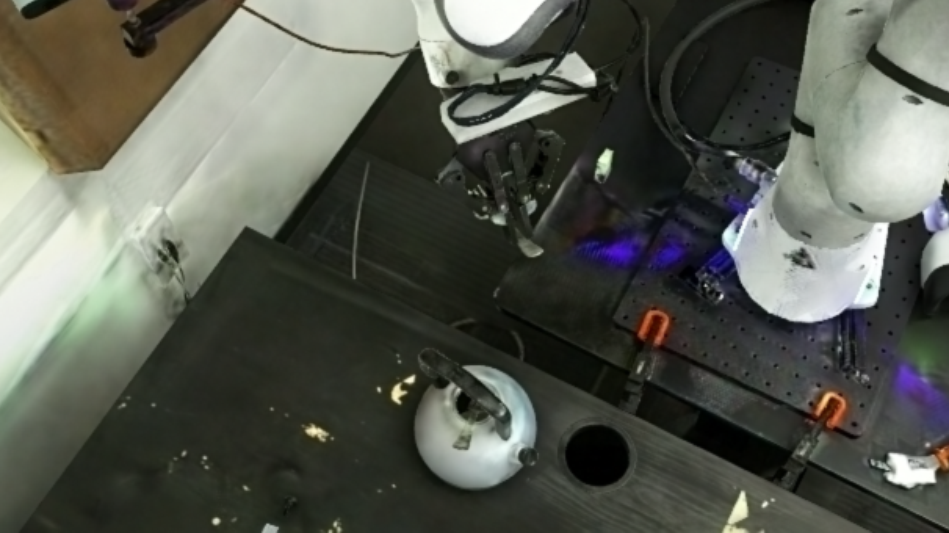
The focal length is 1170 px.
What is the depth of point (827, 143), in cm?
104.6
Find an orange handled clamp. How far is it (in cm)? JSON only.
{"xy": [655, 319], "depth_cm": 136.1}
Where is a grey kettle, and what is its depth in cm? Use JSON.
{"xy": [454, 383], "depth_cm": 122.0}
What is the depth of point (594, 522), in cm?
127.3
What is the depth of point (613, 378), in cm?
216.7
